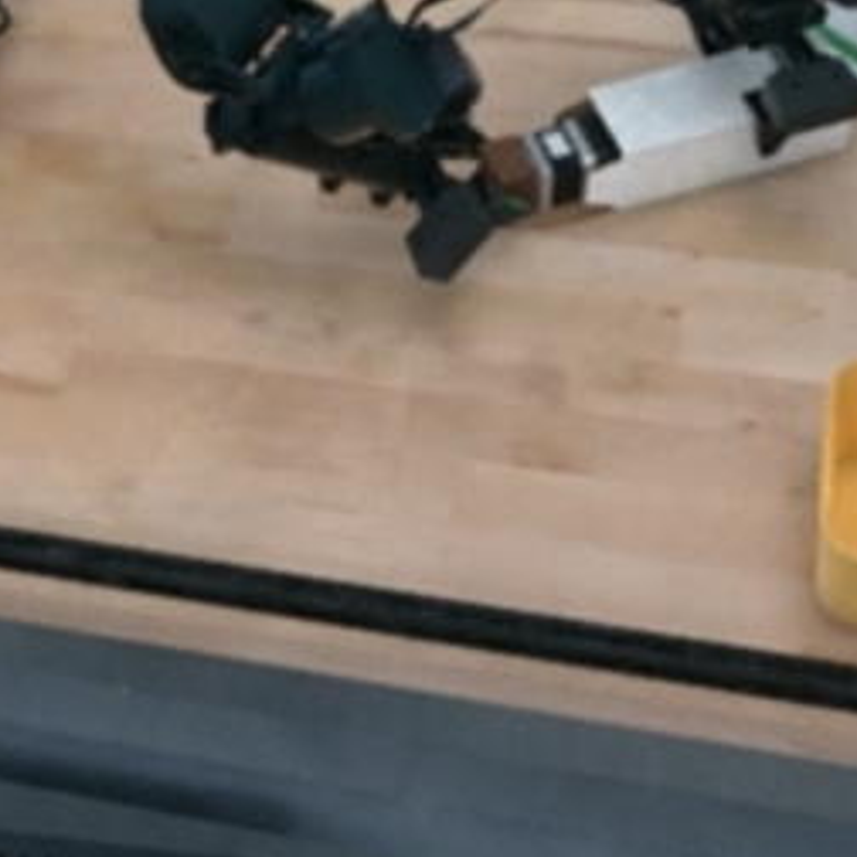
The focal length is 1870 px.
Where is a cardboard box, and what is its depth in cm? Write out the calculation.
Pixel: (688, 103)
Edge pixels: (652, 71), (684, 190)
Span in pixels = √((684 − 652)² + (190 − 71)²) = 123 px
Actual span ≈ 8.1 cm
Depth = focal length × actual span / span in pixels = 1870 × 8.1 / 123 = 123.1 cm
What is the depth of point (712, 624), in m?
1.050
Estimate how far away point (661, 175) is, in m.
1.221
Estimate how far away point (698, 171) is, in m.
1.228
